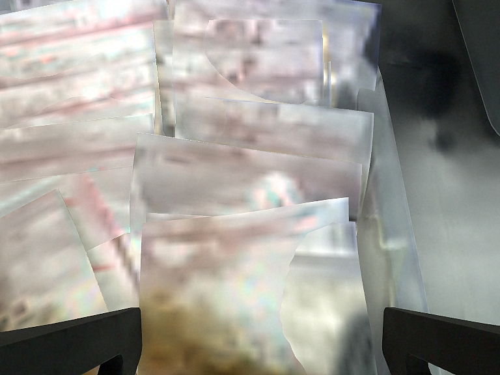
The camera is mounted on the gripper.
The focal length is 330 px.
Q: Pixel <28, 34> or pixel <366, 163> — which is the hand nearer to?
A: It's pixel <366, 163>.
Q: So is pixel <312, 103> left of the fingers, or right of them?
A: Right for pixel <312, 103>.
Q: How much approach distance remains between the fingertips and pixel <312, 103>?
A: Pixel <312, 103>: 4.9 cm.
